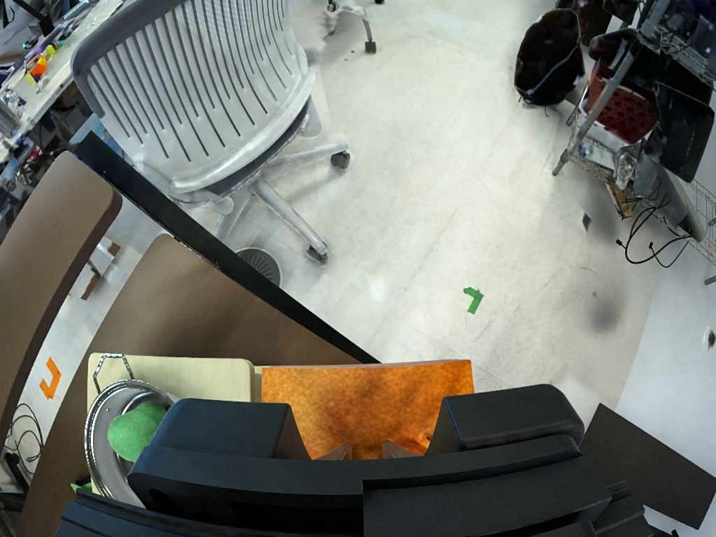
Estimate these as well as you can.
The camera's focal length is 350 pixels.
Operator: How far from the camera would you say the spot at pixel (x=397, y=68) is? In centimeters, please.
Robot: The spot at pixel (x=397, y=68) sits about 138.2 cm away.
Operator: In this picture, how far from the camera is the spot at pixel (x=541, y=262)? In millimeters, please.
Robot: The depth is 1069 mm.
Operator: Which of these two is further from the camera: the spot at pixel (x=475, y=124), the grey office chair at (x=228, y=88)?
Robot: The spot at pixel (x=475, y=124), by depth.
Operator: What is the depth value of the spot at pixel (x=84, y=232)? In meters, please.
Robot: It's 0.236 m away.
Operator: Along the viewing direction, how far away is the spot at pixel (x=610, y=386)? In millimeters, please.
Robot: Approximately 920 mm.
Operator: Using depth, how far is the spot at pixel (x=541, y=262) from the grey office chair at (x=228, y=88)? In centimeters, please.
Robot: Close to 104.1 cm.
